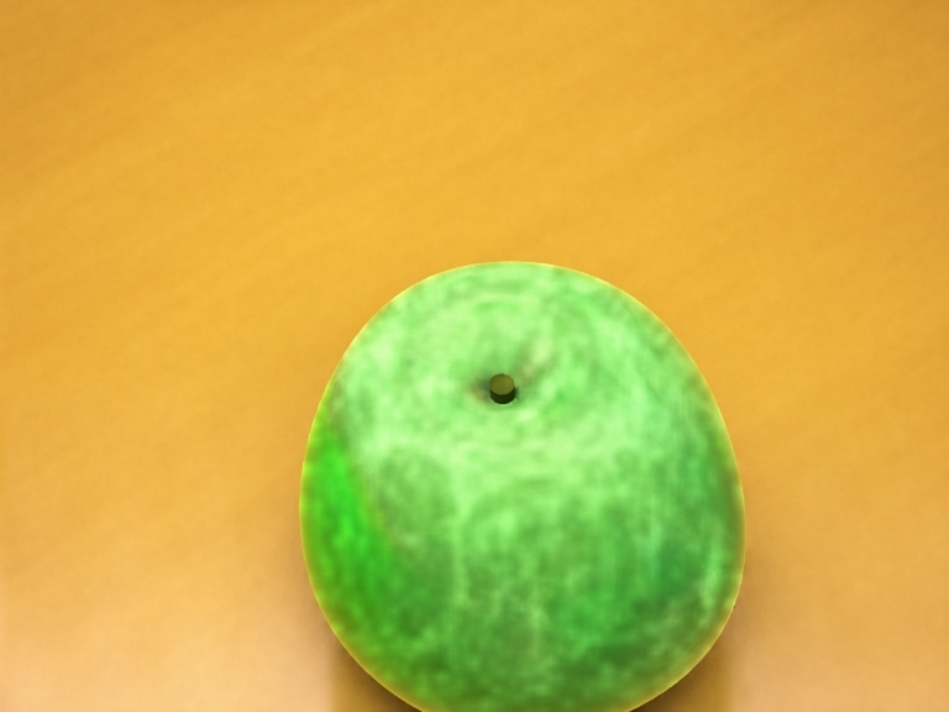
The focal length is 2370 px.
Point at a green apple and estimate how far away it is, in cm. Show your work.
Location: (543, 433)
Opposite edges: (300, 486), (741, 486)
Size in the image = 741 − 300 = 441 px
True size ≈ 7.1 cm
Distance = focal length × true size ÷ size in the image = 2370 × 7.1 ÷ 441 = 38.2 cm
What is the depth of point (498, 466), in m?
0.357
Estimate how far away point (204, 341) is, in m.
0.468
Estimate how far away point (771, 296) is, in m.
0.466
